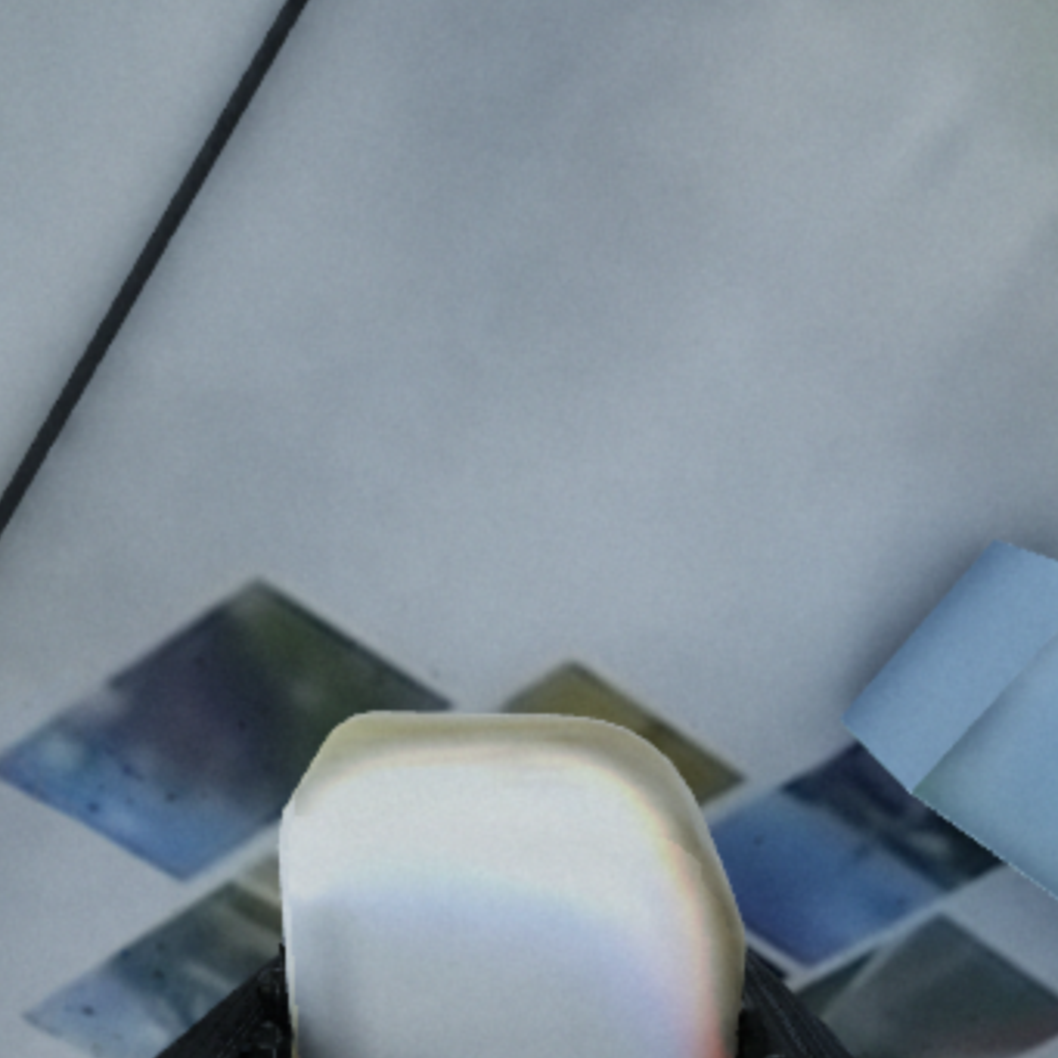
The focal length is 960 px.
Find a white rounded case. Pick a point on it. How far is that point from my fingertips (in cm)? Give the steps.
Where the fingertips would meet: at (520, 987), depth ~ 9.7 cm
White rounded case: at (529, 879), depth ~ 7.1 cm
Forward = object depth - fingertip depth = 7.1 - 9.7 = -2.6 cm
Right of the fingertips ~ 0.1 cm
Down from the fingertips ~ -1.7 cm
Distance = sqrt(forward**2 + right**2 + down**2) = sqrt((-2.6)**2 + 0.1**2 + (-1.7)**2) = 3.1 cm
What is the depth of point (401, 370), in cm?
12.5
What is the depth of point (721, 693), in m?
0.141
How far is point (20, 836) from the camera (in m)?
0.143
